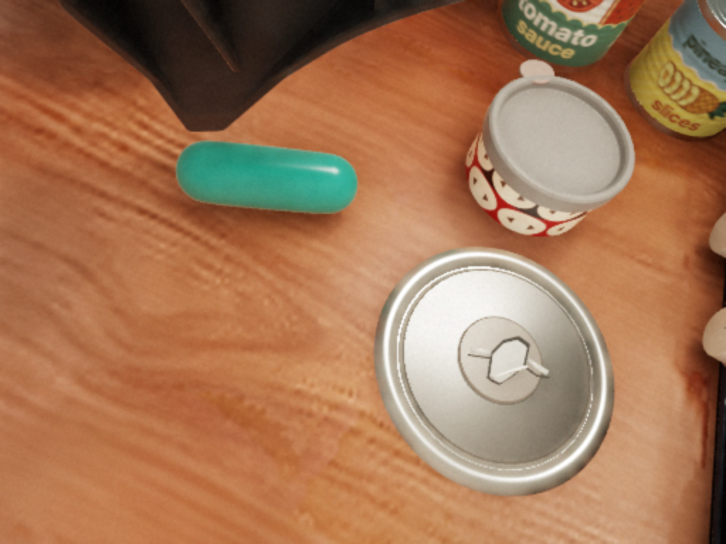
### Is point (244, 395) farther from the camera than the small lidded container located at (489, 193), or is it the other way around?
The small lidded container located at (489, 193)

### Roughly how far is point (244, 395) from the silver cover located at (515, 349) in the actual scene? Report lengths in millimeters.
108 mm

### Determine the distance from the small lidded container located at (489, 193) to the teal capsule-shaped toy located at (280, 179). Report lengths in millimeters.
93 mm

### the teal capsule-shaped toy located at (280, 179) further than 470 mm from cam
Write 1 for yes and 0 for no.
0

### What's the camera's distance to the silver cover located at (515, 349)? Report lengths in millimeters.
225 mm

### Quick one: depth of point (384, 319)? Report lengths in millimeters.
223 mm

